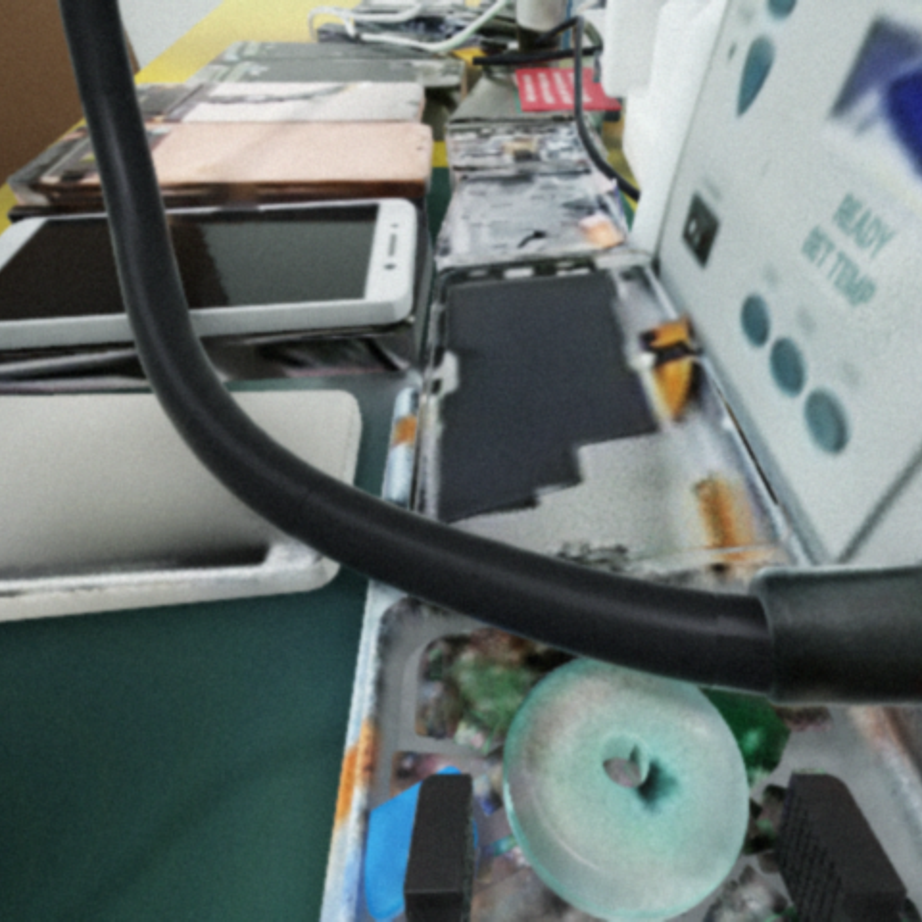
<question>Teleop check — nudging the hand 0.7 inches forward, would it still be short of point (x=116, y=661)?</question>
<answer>yes</answer>
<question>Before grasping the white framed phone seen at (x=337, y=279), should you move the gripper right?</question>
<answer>no</answer>
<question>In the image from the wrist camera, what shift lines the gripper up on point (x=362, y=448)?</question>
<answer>Move the gripper 2.5 inches to the left and 1.0 inches up.</answer>
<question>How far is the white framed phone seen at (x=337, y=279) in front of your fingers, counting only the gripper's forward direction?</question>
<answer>I'd say 5.8 inches.</answer>
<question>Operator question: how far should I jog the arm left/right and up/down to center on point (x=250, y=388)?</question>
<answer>Shift 4.2 inches to the left and 1.4 inches up.</answer>
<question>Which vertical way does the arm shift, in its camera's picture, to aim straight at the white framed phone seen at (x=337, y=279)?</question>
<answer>Move the hand up.</answer>
